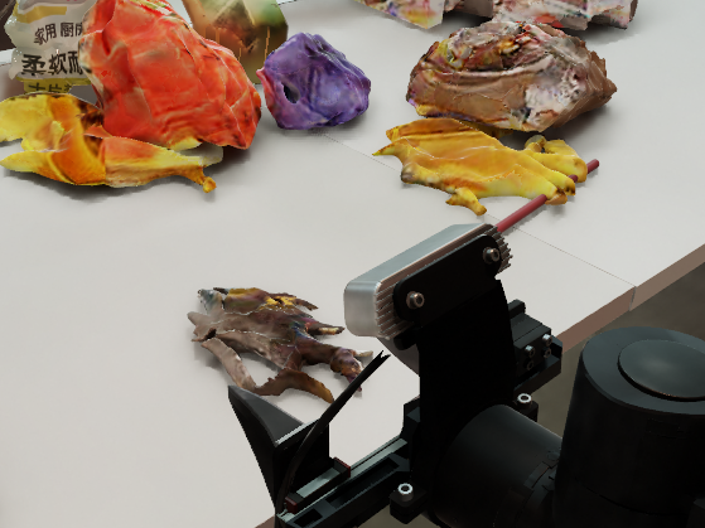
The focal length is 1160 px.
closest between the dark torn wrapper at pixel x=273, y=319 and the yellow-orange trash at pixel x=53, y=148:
dark torn wrapper
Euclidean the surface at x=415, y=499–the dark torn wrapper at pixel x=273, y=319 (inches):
15
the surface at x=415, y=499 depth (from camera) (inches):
19
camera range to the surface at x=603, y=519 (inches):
16
